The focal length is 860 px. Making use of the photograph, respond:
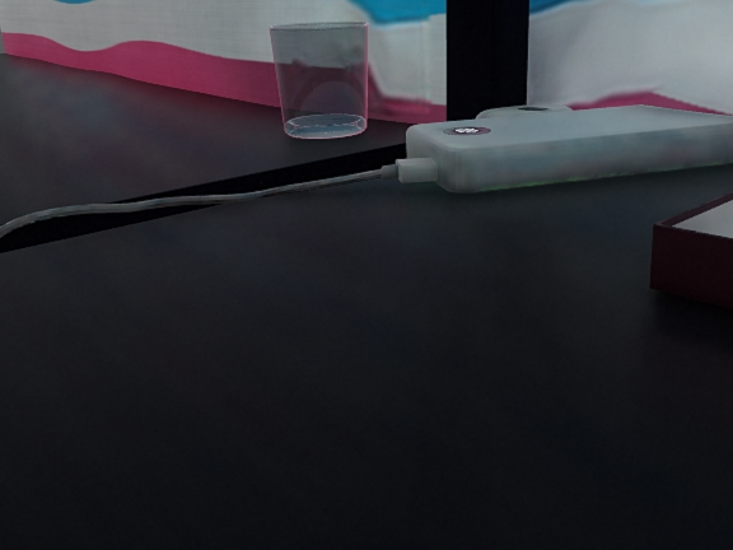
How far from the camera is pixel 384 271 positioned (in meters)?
0.273

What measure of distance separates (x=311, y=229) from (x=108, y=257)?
0.236 feet

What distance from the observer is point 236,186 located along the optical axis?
44.9cm

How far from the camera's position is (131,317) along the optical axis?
24.7 centimetres

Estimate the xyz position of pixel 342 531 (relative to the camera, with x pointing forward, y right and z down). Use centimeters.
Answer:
(14.7, -0.4, 4.4)

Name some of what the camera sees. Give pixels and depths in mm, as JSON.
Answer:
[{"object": "white power bank", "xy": [578, 141], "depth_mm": 363}, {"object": "clear cup", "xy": [313, 84], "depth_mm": 521}, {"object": "white charging cable", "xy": [425, 169], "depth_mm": 364}]

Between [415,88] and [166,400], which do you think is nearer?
[166,400]

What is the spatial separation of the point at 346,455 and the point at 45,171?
370mm

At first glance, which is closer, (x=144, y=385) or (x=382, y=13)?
(x=144, y=385)

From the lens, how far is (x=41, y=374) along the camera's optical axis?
8.42 inches

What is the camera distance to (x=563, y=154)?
14.25 inches

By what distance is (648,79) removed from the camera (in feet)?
1.421

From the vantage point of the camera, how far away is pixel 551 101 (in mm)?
491

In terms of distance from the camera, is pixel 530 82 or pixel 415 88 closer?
pixel 530 82

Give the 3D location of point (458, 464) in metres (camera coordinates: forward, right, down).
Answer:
(0.164, 0.018, 0.036)

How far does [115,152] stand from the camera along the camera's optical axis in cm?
52.9

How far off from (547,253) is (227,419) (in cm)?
13.5

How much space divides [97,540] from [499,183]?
247 mm
